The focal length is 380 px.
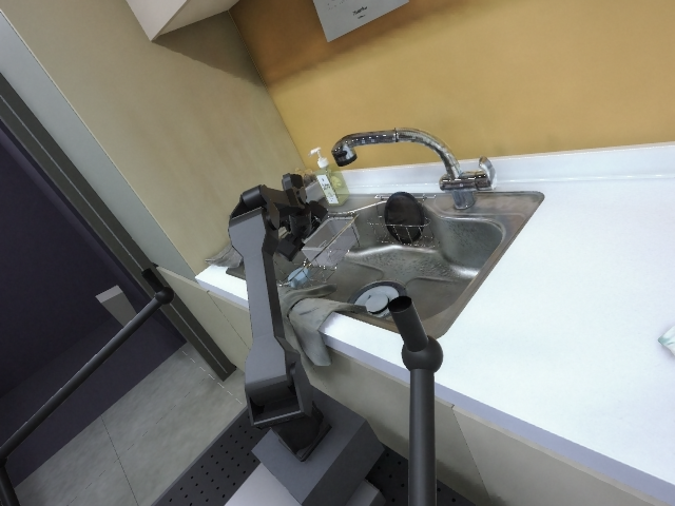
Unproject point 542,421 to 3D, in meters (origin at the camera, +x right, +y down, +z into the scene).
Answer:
(0.249, 0.205, 0.461)

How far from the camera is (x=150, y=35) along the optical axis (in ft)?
3.712

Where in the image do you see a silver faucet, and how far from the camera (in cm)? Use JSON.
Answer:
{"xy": [483, 178], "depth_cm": 87.6}

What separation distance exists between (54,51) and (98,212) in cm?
83.3

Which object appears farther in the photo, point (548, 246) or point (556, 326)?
point (548, 246)

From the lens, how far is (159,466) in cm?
184.7

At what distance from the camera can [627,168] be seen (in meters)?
0.774

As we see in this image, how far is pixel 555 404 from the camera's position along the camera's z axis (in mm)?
471

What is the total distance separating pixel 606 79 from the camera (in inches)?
28.35

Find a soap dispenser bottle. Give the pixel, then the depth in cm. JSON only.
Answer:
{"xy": [332, 193], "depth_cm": 129.2}

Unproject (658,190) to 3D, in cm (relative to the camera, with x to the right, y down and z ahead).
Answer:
(60.4, -11.8, 71.3)

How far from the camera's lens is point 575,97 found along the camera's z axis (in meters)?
0.773

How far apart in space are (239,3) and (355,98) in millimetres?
517

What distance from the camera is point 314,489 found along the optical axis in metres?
0.515

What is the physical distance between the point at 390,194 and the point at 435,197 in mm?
171

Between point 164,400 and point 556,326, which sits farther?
point 164,400

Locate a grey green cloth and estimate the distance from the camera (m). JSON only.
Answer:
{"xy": [311, 311], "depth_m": 0.819}

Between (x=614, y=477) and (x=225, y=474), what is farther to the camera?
(x=225, y=474)

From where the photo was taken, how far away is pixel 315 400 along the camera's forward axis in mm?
639

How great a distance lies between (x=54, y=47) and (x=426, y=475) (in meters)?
1.308
